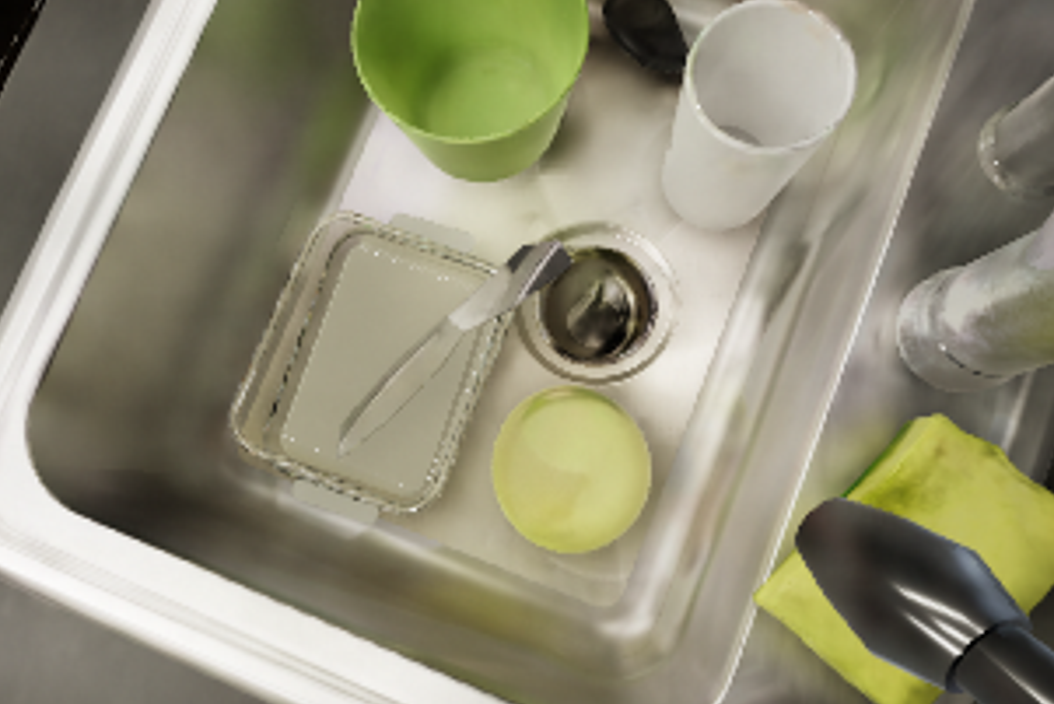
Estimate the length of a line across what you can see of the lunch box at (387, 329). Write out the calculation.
Actual size ~ 17.7 cm
Opposite edges: (322, 482), (427, 238)
Apparent size = sqrt((427 - 322)**2 + (482 - 238)**2) = 266 px
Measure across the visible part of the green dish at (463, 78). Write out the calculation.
Actual size ~ 14.2 cm
Opposite edges: (353, 57), (583, 57)
Apparent size = 583 - 353 = 230 px
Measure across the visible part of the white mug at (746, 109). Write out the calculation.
Actual size ~ 8.6 cm
Opposite edges: (687, 56), (805, 161)
Apparent size = sqrt((805 - 687)**2 + (161 - 56)**2) = 158 px
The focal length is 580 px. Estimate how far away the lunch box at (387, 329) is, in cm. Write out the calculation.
Distance = focal length * actual size / apparent size = 580 * 17.7 / 266 = 38.6 cm
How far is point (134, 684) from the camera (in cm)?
27.6
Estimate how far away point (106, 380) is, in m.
0.330
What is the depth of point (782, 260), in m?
0.400
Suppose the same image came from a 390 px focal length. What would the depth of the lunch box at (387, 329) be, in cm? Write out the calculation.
Distance = focal length * actual size / apparent size = 390 * 17.7 / 266 = 26.0 cm
